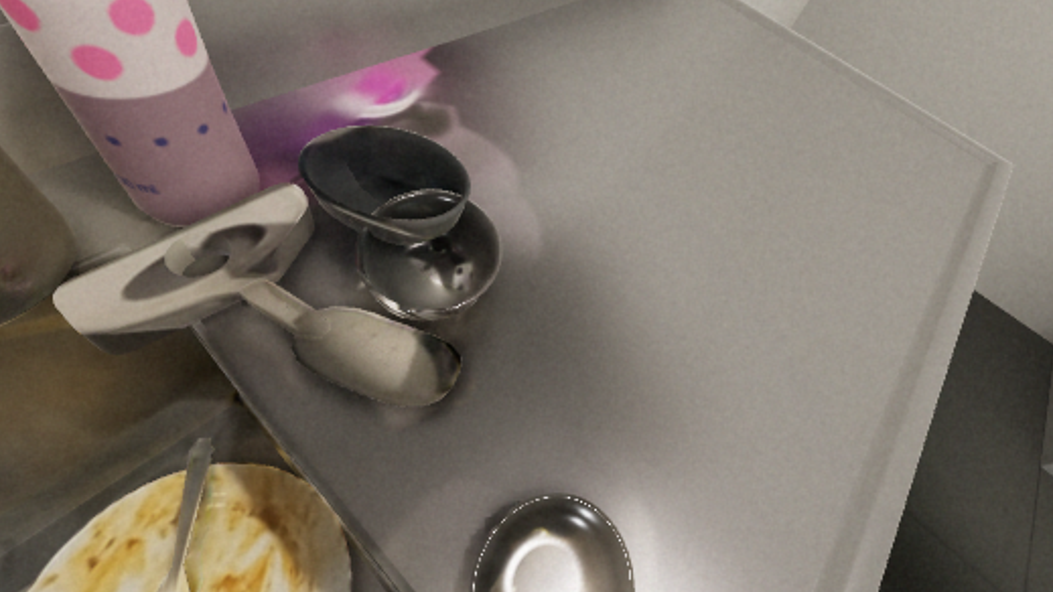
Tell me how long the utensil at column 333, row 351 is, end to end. 4.7 in
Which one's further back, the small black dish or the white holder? the small black dish
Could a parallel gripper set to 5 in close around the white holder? yes
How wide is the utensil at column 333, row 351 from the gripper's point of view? 1.8 in
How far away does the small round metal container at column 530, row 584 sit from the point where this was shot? 9.7 in
